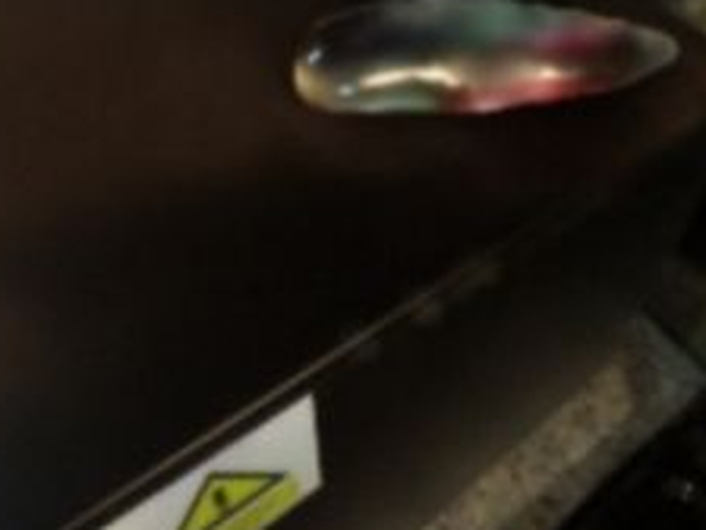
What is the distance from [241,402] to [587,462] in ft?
1.121

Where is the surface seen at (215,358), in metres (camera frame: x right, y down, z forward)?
(-0.034, 0.023, 0.197)

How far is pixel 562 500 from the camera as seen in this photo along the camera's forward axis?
17.37 inches

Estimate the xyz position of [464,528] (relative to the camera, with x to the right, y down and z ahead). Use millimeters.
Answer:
(76, 163, 438)

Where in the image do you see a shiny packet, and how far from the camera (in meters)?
[483, 58], 0.238 meters

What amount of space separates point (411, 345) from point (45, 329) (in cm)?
10.1

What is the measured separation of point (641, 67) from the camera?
0.802 ft

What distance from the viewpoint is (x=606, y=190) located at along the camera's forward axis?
0.232m

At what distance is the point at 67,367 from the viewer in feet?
0.656

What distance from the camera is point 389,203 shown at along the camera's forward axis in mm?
226

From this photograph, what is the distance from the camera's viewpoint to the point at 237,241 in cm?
22.1

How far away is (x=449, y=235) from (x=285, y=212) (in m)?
0.054

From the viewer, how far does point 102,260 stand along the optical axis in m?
0.220

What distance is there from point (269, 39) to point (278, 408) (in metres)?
0.162

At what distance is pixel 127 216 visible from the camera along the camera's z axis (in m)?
0.230
